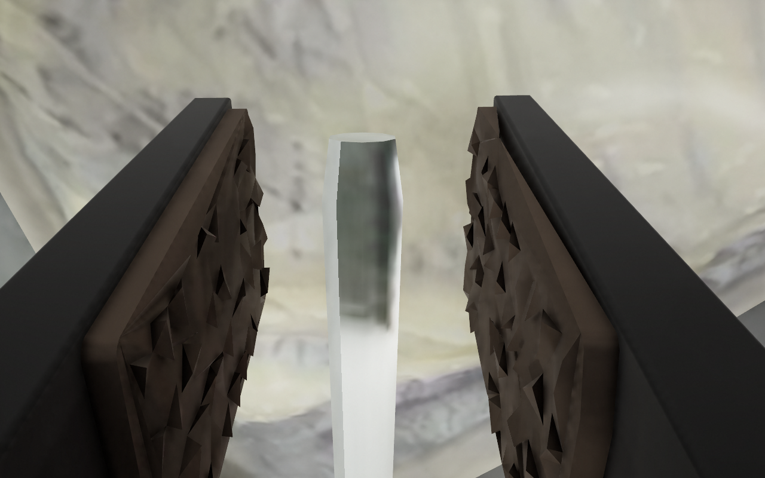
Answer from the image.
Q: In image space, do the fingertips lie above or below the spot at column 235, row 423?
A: above
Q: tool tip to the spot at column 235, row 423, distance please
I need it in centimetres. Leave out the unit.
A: 16.0
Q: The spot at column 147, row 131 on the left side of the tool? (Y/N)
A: Y
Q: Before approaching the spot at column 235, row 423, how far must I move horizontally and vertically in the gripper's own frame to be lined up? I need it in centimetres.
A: 4.4 left, then 12.0 down
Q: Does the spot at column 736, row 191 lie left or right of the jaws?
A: right
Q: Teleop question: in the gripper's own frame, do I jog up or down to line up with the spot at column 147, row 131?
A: down
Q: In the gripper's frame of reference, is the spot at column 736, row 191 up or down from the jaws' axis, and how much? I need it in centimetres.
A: 4.3 down
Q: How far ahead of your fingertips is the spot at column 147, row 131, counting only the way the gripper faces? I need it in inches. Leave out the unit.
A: 4.3
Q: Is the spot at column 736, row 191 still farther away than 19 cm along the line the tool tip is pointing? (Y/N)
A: N
